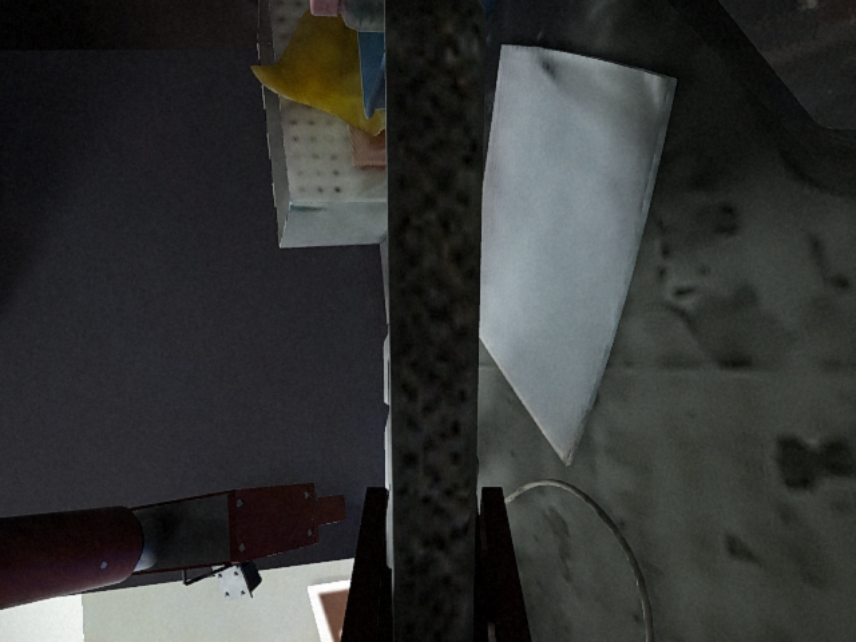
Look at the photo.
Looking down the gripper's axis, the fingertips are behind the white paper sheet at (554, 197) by 20.2 centimeters.
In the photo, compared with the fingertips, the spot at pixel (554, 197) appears higher.
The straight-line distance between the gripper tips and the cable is 19.9 centimeters.
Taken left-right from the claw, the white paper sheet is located 6.3 centimeters right.
